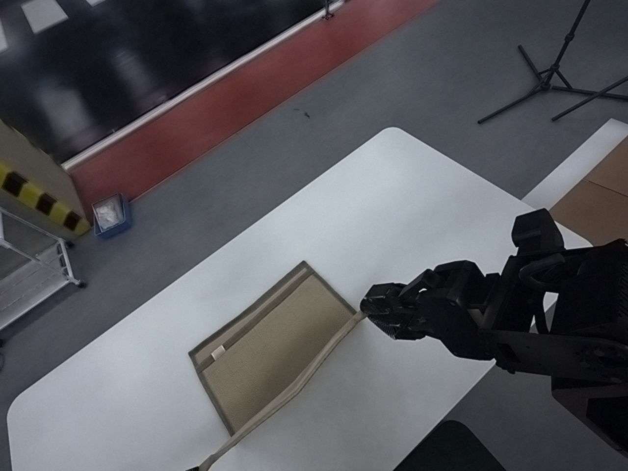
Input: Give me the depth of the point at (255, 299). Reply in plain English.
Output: The point at (255, 299) sits about 69.6 cm away.
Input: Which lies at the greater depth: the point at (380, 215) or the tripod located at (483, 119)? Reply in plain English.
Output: The more distant is the tripod located at (483, 119).
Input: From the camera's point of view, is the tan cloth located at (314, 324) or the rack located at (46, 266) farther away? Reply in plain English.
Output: The rack, by depth.
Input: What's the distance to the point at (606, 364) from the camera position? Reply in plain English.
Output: I'd estimate 18.3 cm.
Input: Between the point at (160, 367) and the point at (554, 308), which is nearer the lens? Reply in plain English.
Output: The point at (160, 367), by the look of it.
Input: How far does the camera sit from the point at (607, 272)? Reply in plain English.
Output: I'd estimate 20.1 cm.
